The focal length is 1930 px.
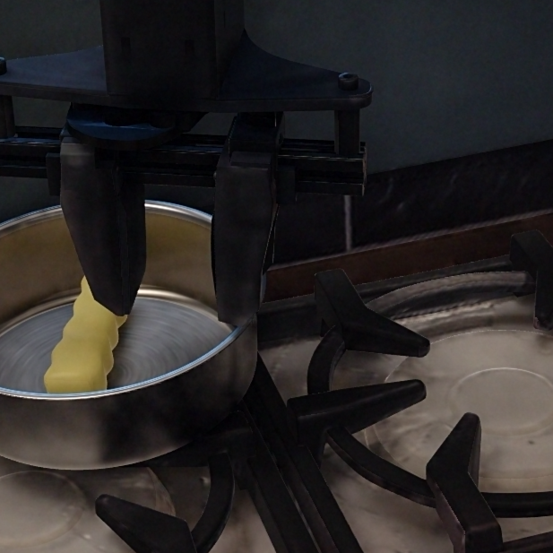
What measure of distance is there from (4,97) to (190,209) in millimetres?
88

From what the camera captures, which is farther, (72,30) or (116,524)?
(72,30)

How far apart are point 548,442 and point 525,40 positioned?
0.13 metres

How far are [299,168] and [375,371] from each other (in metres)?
0.11

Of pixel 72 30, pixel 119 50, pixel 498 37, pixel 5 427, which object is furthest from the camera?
pixel 498 37

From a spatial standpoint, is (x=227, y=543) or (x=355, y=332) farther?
(x=355, y=332)

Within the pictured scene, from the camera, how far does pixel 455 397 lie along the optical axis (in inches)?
21.83

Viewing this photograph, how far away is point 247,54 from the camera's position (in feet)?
1.63

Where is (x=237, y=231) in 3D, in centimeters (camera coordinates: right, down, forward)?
(-1.0, -1.1, 48.8)

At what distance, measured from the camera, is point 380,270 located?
2.127ft

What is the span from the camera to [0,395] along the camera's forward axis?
0.50 meters

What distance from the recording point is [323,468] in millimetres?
545

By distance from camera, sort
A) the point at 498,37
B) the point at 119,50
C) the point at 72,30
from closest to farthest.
the point at 119,50, the point at 72,30, the point at 498,37

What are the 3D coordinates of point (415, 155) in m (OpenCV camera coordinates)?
(0.044, -0.038, 0.605)

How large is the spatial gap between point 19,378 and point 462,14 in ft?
0.56

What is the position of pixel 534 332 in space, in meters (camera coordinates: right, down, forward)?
(0.080, 0.017, 0.597)

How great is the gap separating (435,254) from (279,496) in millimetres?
162

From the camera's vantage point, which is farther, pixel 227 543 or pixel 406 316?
pixel 406 316

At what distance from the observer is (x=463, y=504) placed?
495 mm

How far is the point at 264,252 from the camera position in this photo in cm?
49.1

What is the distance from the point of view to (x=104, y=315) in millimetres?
550

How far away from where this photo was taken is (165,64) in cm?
47.0

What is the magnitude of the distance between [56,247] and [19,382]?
4.7cm
